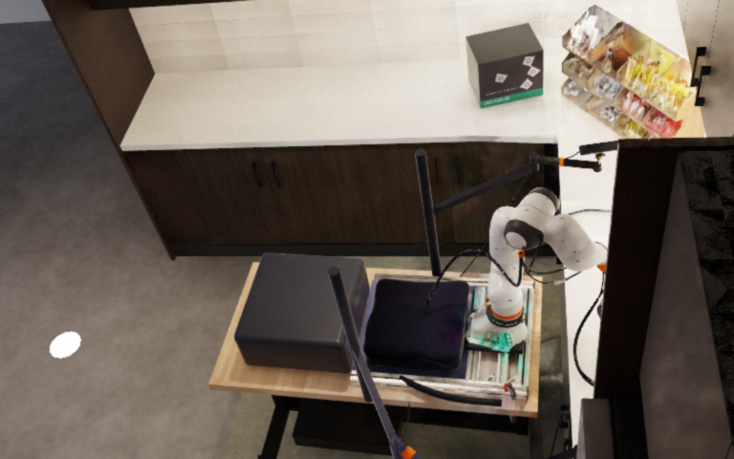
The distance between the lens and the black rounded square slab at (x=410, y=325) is 9.7 feet.
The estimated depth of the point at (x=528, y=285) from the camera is 10.3 feet.
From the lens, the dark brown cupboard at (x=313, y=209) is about 13.8 feet away.
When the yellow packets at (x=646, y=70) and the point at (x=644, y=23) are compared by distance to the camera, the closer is the yellow packets at (x=646, y=70).
